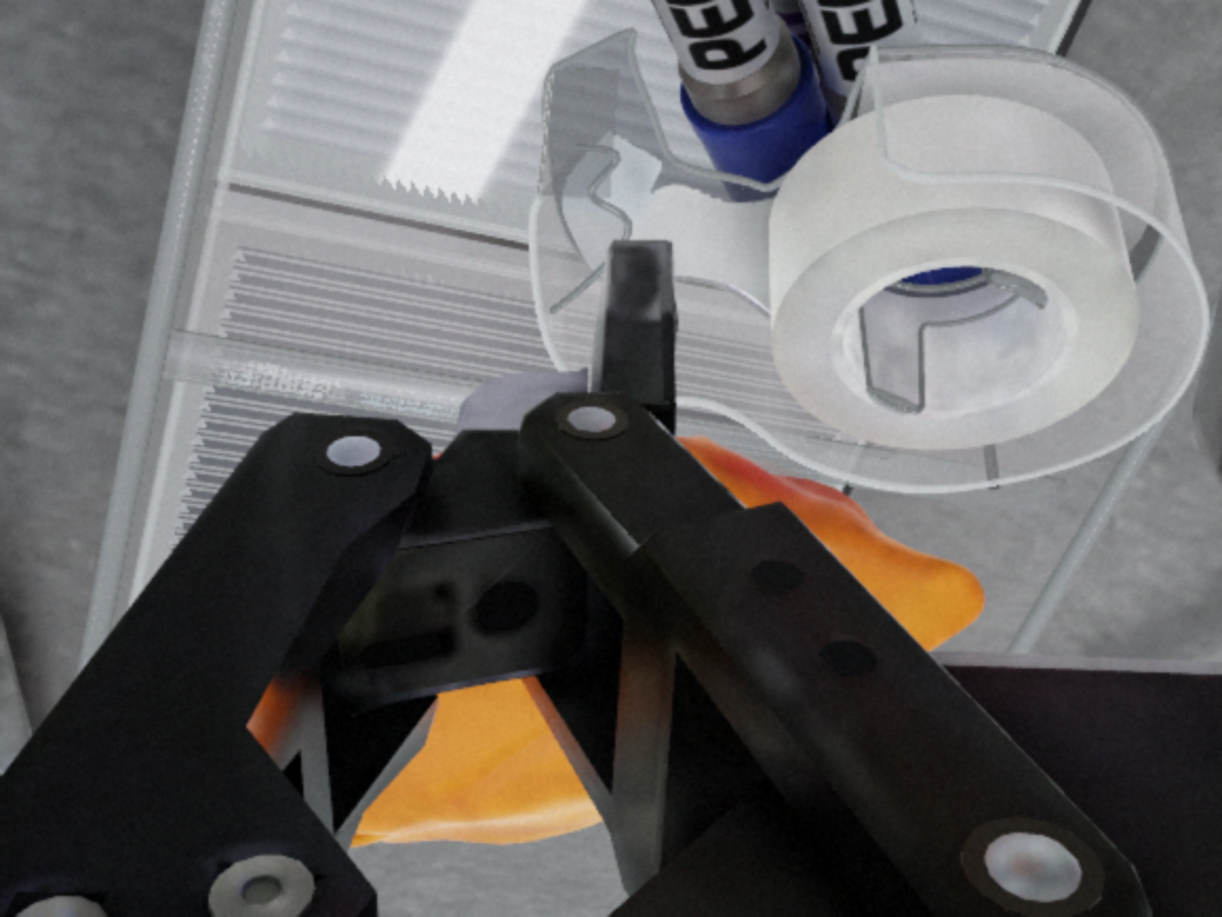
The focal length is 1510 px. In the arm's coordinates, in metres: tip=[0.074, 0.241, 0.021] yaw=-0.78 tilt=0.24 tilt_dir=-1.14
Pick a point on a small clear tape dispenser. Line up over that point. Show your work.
Small clear tape dispenser: pixel (761, 279)
Spot straight below the gripper: (839, 179)
Error right in the picture: about -0.011 m
Error up in the picture: about -0.012 m
Picture right, in the arm's axes = (cos(yaw), sin(yaw)) = (cos(-0.78), sin(-0.78)) = (0.711, -0.703)
Picture up, in the arm's axes = (-sin(yaw), cos(yaw)) = (0.703, 0.711)
Move = error right * picture right + error up * picture up = -0.011 * (0.711, -0.703) + (-0.012) * (0.703, 0.711) = (-0.016, -0.001) m
New position = tip + move = (0.074, 0.241) + (-0.016, -0.001) = (0.058, 0.240) m
Length of the move = sqrt((-0.016)^2 + (-0.001)^2) = 0.016 m
Lined up to begin with (within 0.02 m)? 0.016 < 0.02, so yes
